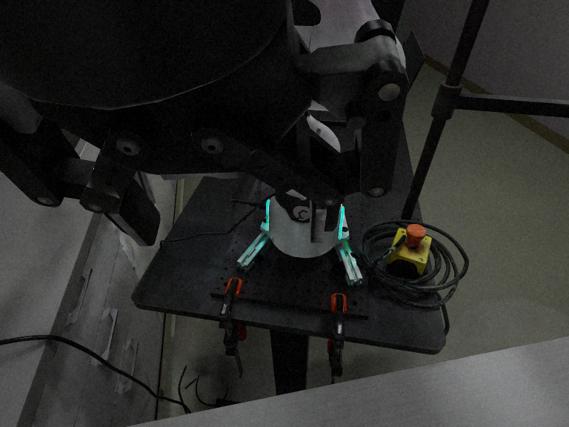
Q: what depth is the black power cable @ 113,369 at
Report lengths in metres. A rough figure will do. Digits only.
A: 0.79
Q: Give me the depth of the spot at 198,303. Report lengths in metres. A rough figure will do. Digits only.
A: 0.63
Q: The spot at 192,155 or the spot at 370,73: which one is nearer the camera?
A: spot at 370,73
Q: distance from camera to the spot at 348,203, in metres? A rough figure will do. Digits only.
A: 0.83
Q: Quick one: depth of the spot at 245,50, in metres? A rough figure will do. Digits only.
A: 0.07
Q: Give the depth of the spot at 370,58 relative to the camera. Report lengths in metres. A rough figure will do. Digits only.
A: 0.09
